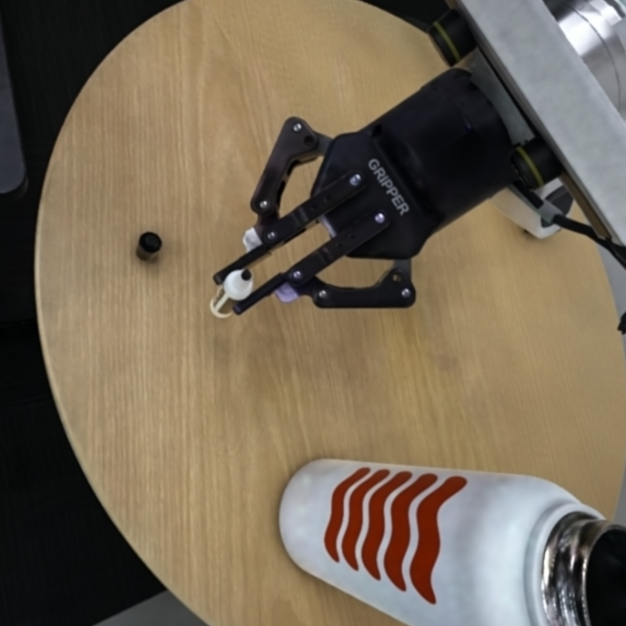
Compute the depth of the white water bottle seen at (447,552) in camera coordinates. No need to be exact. ~22 centimetres
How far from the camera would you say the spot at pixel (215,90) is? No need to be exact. ~44 centimetres
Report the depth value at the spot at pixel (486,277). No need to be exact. ~58 centimetres
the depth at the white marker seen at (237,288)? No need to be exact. ~25 centimetres
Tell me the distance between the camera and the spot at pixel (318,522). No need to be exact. ~32 centimetres
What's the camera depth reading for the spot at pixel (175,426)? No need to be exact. ~34 centimetres
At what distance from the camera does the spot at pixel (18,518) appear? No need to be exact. ~80 centimetres
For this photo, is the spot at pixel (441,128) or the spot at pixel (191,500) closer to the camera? The spot at pixel (441,128)
